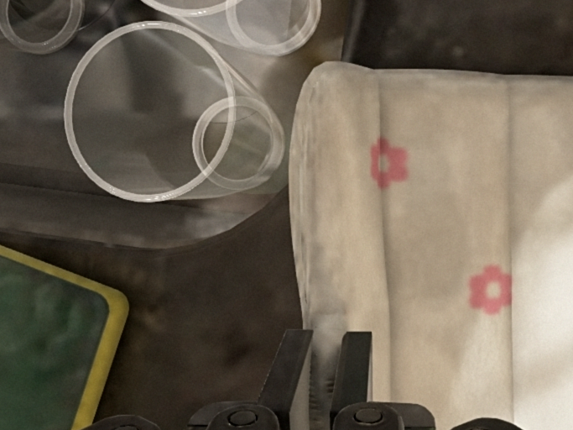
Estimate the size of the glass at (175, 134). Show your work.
Real size: about 9.6 cm
Opposite edges: (86, 52), (238, 192)
Size in pixels = sqrt((238 - 86)^2 + (192 - 52)^2) = 207 px
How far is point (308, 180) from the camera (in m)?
0.177
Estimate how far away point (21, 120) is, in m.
0.438
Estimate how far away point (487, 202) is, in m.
0.232
